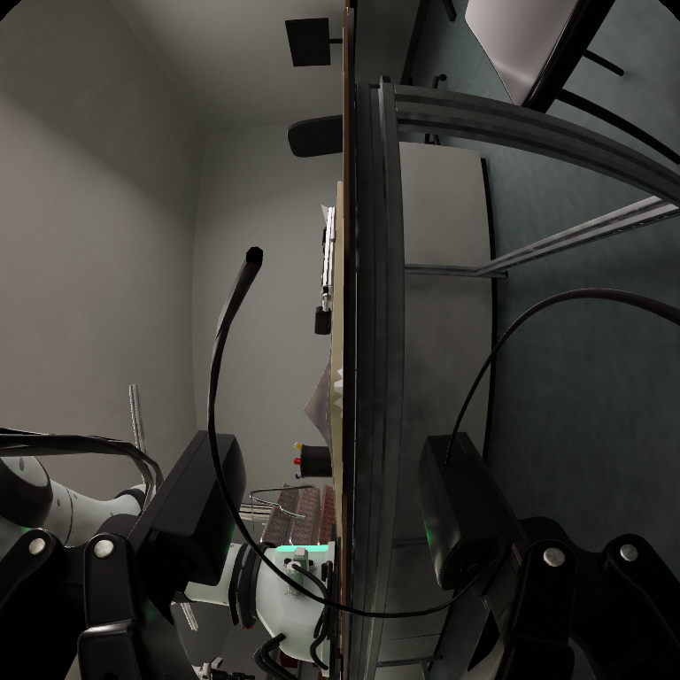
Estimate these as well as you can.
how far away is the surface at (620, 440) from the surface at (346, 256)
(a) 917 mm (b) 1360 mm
(a) 917 mm
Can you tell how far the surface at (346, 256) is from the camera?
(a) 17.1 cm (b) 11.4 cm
(a) 17.1 cm
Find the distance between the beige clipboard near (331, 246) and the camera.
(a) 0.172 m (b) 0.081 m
(a) 0.172 m
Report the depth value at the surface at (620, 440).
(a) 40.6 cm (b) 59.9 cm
(b) 59.9 cm
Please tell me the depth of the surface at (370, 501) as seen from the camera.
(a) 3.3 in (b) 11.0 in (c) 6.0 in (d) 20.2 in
(b) 11.0 in
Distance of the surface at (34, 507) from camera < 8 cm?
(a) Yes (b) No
(b) No
